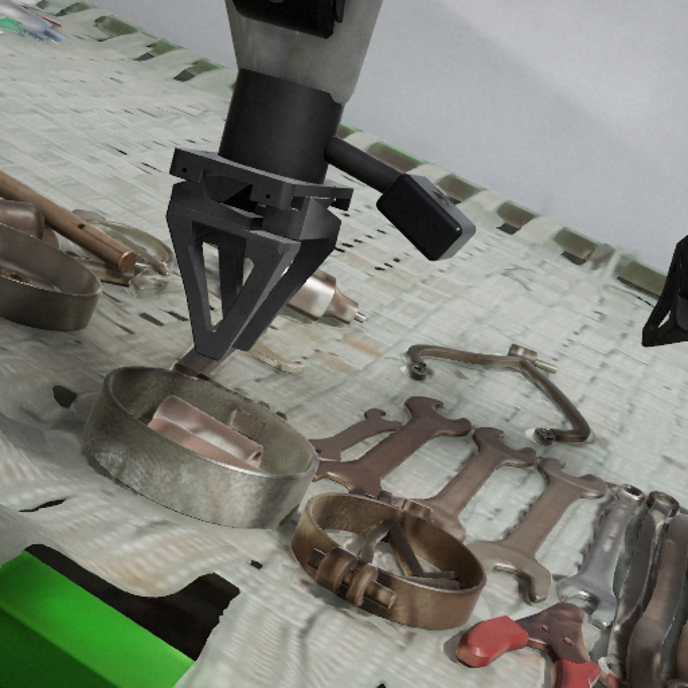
The large metal ring at 294,461 is how far from the camera in m? Digits only. 0.619
Which of these is closer to the viewer: the ring spanner at 640,657 or the spot at 501,196? ring spanner at 640,657
Checking: how far is the open end wrench at 492,449 from the large metal ring at 294,461 in m? Digits only. 0.228
What is the distance between the brown metal clamp ring at 433,595 and the ring spanner at 640,657, measured point to point in m? Digits only. 0.121
Check whether the distance from the camera to the open end wrench at 492,449 exceeds 0.4 meters. True or false? true
Can you tell me whether the spot at 508,325 or the brown metal clamp ring at 433,595 is closer to the camera? brown metal clamp ring at 433,595
how much deeper in the frame is the spot at 602,270 than the spot at 436,407
Answer in m. Digits only. 0.609
